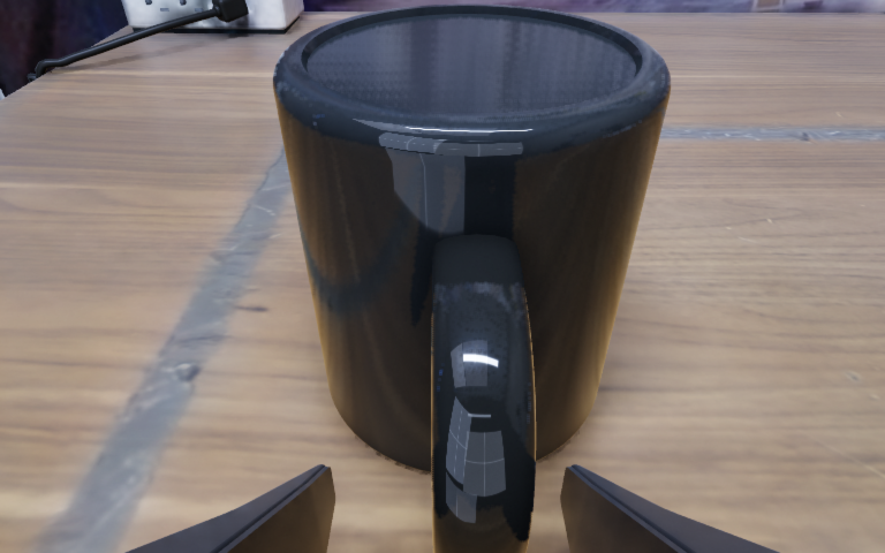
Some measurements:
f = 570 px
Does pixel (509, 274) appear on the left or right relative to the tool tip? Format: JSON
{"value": "right"}
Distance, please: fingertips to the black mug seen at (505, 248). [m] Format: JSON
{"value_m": 0.053}
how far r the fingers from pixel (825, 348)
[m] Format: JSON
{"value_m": 0.157}
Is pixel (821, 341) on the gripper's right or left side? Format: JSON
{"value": "right"}
